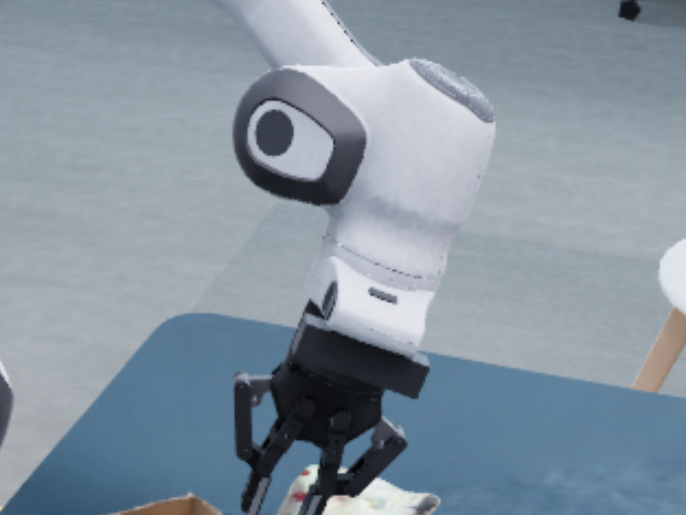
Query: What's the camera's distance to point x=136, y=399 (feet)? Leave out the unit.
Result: 6.9
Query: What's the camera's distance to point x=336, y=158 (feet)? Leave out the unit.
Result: 4.8
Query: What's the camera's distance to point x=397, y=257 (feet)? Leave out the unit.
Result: 4.8
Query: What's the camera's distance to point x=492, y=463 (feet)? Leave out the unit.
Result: 6.7
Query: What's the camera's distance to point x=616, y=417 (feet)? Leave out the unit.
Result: 7.0
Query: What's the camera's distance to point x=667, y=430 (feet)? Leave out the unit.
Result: 6.9
